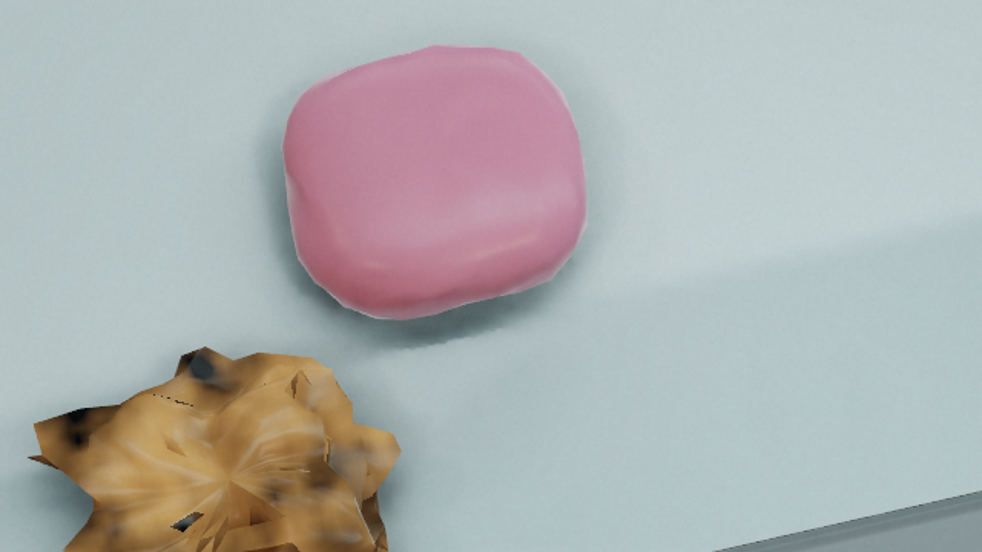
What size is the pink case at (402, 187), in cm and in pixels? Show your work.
Real size ≈ 8.4 cm
Opposite edges: (290, 217), (579, 141)
Apparent size = √((579 − 290)² + (217 − 141)²) = 299 px
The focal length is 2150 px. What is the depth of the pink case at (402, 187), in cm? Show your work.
Distance = focal length × real size / apparent size = 2150 × 8.4 / 299 = 60.4 cm
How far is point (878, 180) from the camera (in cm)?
63.3
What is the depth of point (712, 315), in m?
0.615
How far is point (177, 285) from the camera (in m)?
0.619
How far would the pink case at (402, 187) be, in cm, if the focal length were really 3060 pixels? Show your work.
Distance = focal length × real size / apparent size = 3060 × 8.4 / 299 = 86.0 cm
